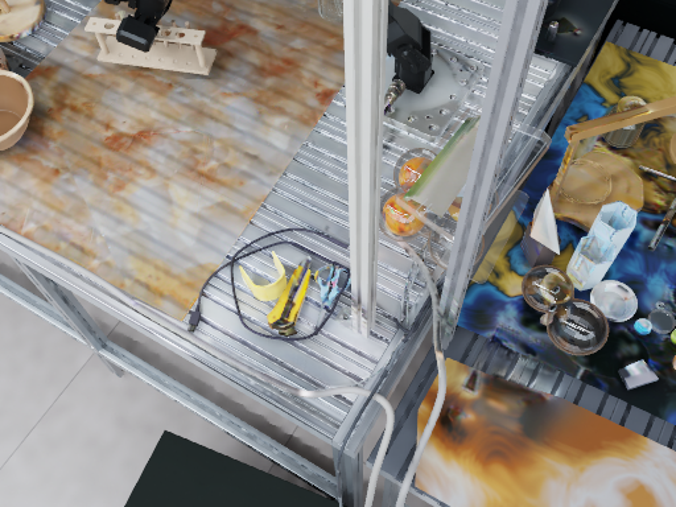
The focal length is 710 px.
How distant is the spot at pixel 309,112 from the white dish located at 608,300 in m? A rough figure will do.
0.7m
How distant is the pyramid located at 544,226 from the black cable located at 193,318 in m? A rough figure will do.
0.6m
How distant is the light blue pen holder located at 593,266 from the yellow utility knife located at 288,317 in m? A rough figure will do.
0.5m
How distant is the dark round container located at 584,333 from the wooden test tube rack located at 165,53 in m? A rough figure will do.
1.0m
